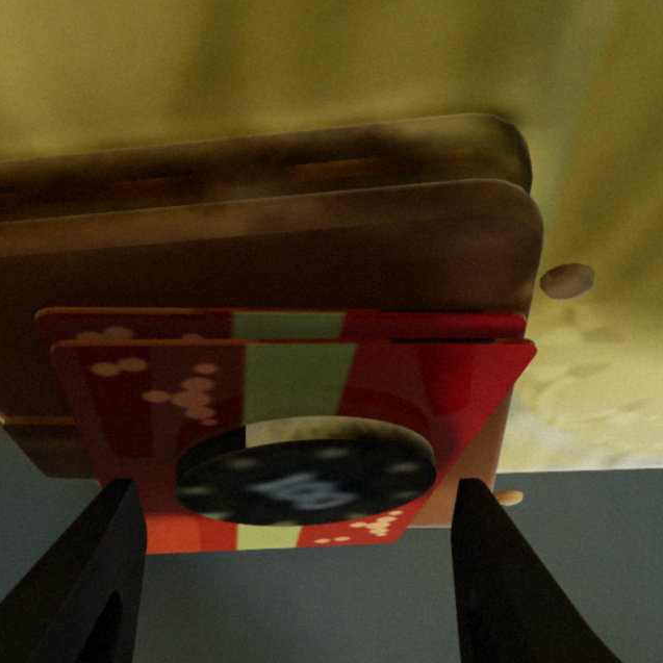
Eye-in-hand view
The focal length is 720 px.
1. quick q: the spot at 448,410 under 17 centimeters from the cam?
yes
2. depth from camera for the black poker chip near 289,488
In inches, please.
approx. 4.3 inches
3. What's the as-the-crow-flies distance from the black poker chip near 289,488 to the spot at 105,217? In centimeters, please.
approx. 5.1 centimeters
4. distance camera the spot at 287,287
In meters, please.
approx. 0.080 meters
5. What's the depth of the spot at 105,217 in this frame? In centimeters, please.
approx. 7.6 centimeters
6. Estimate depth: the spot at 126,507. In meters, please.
approx. 0.101 meters
